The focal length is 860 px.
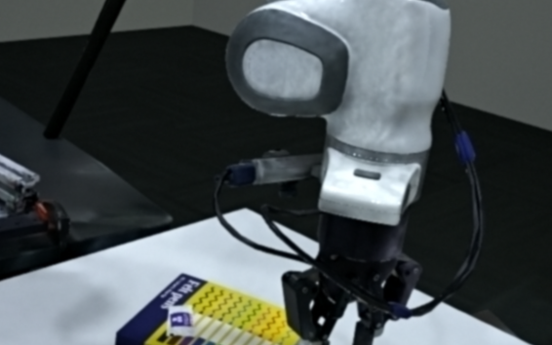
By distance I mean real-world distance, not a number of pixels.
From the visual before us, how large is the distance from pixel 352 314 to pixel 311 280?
0.938ft

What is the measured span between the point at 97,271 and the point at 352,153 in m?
0.46

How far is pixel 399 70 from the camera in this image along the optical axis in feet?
2.20

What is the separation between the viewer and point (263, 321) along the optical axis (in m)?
0.95

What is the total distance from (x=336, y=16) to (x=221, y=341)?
0.38 meters

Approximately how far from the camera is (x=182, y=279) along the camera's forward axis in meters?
1.01

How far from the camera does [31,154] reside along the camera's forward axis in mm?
1379

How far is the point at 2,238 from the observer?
1078mm

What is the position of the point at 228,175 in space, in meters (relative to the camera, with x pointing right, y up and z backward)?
(-0.042, -0.003, -0.759)

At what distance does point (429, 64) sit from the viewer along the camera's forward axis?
67.6cm

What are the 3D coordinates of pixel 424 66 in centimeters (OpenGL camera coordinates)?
(11.5, 8.2, -67.4)

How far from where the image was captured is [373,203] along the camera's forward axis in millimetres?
661

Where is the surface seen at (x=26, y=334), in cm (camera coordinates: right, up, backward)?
(-26.0, -17.0, -88.7)

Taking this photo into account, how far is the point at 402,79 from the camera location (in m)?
0.67

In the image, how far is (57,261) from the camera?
1.09m
